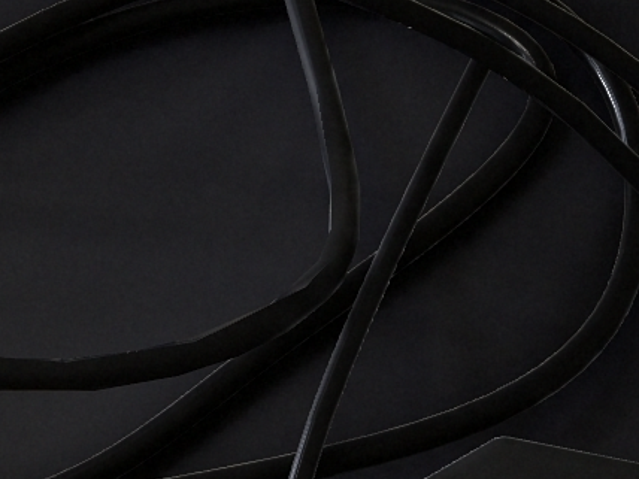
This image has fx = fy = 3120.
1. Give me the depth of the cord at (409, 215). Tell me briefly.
The depth is 775 mm.
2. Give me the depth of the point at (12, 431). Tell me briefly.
810 mm from the camera.
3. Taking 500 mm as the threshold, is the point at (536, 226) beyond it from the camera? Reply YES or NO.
YES
